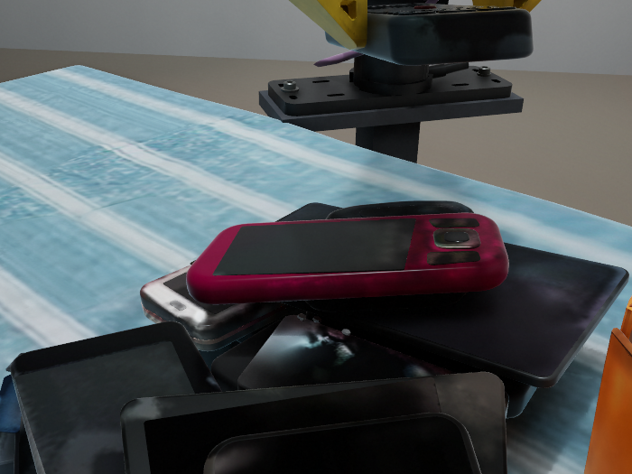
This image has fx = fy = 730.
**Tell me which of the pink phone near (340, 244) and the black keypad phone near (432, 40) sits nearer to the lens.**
the black keypad phone

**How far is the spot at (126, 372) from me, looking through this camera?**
24.9cm

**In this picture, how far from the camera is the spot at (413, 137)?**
62.9cm

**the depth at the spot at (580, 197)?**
154.7cm

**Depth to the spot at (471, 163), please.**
169.3cm

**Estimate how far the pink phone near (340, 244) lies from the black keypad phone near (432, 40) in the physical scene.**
8.8cm

